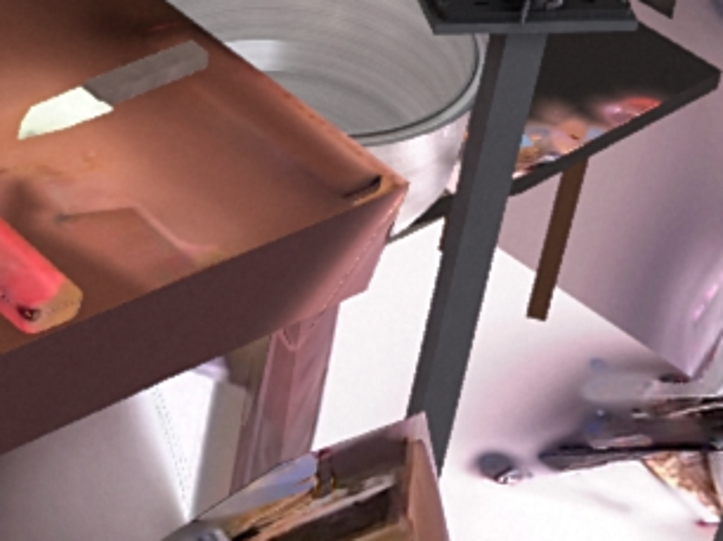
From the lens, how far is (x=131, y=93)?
2047mm

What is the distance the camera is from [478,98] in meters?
2.204

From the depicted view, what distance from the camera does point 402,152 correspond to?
235.5 cm

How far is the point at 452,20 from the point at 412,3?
535 millimetres

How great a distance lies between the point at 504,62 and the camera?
2136 mm

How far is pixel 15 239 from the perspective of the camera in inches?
72.24

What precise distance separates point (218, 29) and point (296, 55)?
10.7 cm

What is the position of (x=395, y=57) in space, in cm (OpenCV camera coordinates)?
(4.2, -25.9, 265.2)

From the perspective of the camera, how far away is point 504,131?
2.196m

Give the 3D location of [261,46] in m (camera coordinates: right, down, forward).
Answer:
(-0.124, -0.277, 2.685)

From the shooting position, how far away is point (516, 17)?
208.5 centimetres

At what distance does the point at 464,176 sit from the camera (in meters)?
2.259

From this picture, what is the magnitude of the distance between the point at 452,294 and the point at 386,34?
0.448 m

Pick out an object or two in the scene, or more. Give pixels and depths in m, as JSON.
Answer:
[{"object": "kitchen knife", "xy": [128, 81], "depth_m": 2.041}]
